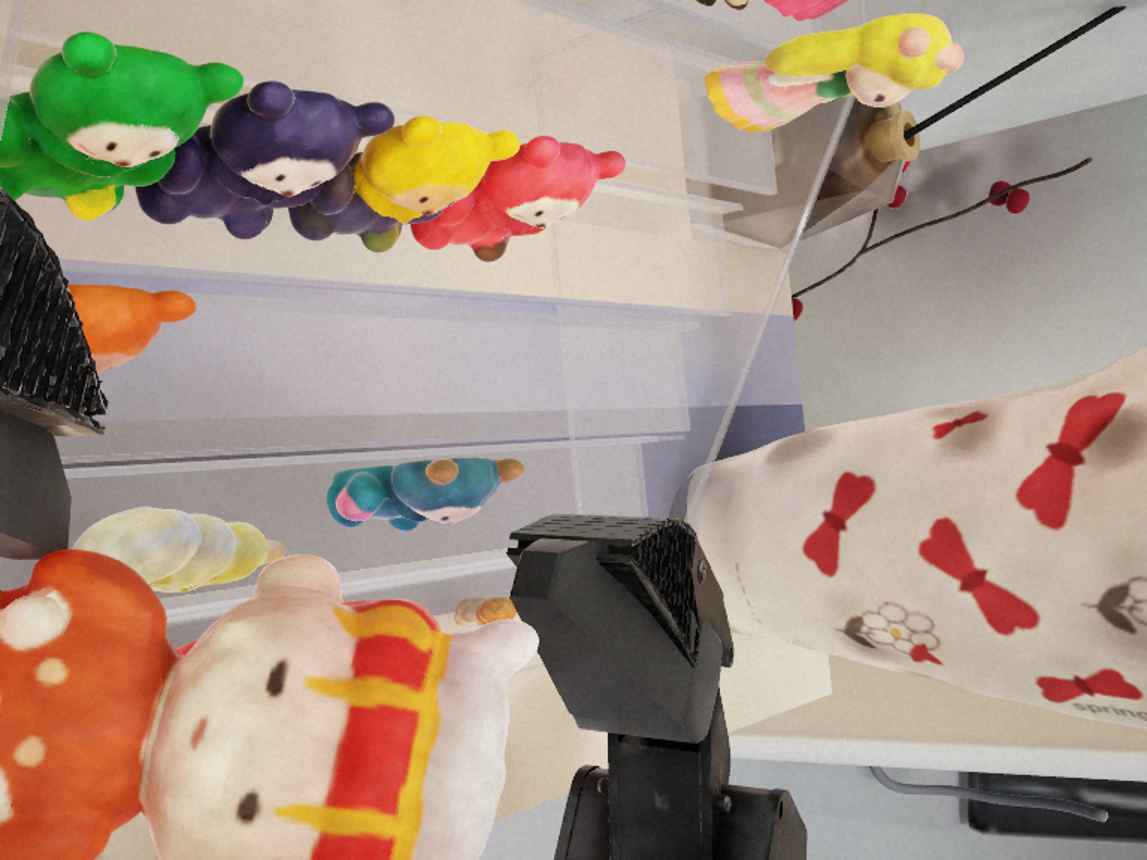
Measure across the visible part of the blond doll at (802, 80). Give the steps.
Real span ≈ 8.3 cm
Endpoints: (711, 101), (958, 45)
Span in pixels = √((958 − 711)² + (101 − 45)²) = 253 px
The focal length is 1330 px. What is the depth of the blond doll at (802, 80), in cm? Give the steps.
Depth = focal length × real span / span in pixels = 1330 × 8.3 / 253 = 43.6 cm
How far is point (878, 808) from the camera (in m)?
1.626
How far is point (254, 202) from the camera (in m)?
0.316
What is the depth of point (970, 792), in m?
1.585
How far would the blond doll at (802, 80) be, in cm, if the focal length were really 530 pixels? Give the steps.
Depth = focal length × real span / span in pixels = 530 × 8.3 / 253 = 17.4 cm
